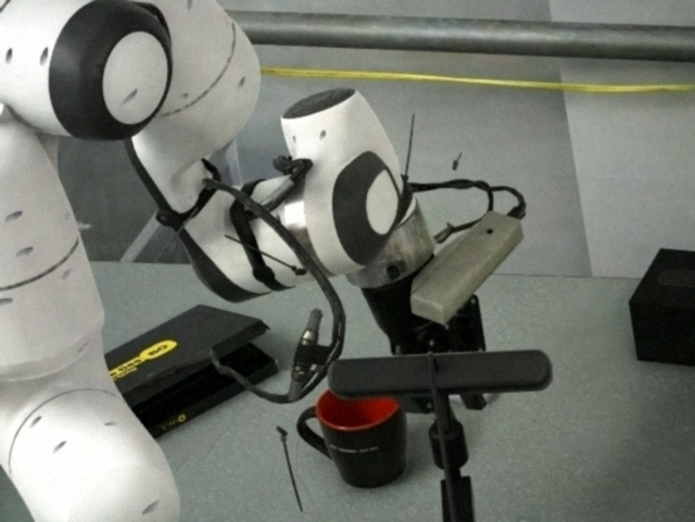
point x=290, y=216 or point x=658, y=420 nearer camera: Point x=290, y=216.
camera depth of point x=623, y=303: 9 ft.
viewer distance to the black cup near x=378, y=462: 8 ft.
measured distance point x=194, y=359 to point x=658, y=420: 2 ft.
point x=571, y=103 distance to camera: 10 ft.
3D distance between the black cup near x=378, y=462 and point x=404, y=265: 1 ft.
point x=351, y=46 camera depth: 10 ft.
